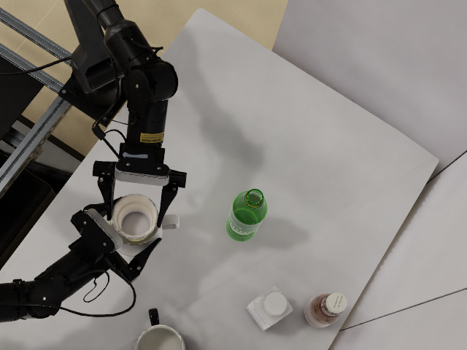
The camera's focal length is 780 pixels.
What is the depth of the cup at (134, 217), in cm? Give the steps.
Real size ≈ 7.3 cm
Edge pixels: (134, 193), (134, 238)
Size in pixels = 238 − 193 = 45 px
Distance = focal length × real size / size in pixels = 780 × 7.3 / 45 = 126.5 cm
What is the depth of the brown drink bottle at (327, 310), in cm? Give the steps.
Real size ≈ 5.7 cm
Edge pixels: (318, 293), (333, 322)
Size in pixels = √((333 − 318)² + (322 − 293)²) = 33 px
Distance = focal length × real size / size in pixels = 780 × 5.7 / 33 = 134.7 cm
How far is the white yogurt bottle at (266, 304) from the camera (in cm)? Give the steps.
Real size ≈ 5.4 cm
Edge pixels: (260, 295), (278, 320)
Size in pixels = √((278 − 260)² + (320 − 295)²) = 31 px
Distance = focal length × real size / size in pixels = 780 × 5.4 / 31 = 135.9 cm
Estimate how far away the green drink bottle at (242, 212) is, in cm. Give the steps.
Real size ≈ 5.8 cm
Edge pixels: (231, 207), (261, 222)
Size in pixels = √((261 − 231)² + (222 − 207)²) = 34 px
Distance = focal length × real size / size in pixels = 780 × 5.8 / 34 = 133.1 cm
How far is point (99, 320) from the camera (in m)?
1.437
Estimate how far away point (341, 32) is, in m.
1.434
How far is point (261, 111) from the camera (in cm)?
158.2
